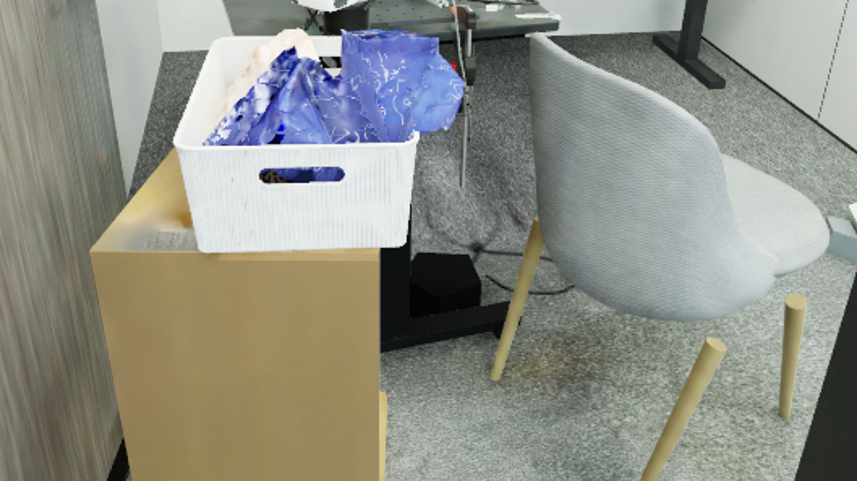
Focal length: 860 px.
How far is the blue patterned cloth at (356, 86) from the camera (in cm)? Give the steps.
Physical size ≈ 27.5 cm
Endpoints: (251, 88), (464, 84)
Size in the image = √((464 − 251)² + (88 − 84)²) = 213 px
Depth = focal length × physical size ÷ size in the image = 860 × 27.5 ÷ 213 = 111.0 cm
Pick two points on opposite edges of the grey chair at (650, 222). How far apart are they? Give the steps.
Physical size ≈ 53.3 cm
Endpoints: (538, 209), (829, 244)
Size in the image = √((829 − 538)² + (244 − 209)²) = 293 px
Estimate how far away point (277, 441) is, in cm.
122.0
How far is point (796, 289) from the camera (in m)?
2.209
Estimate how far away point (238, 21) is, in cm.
153.7
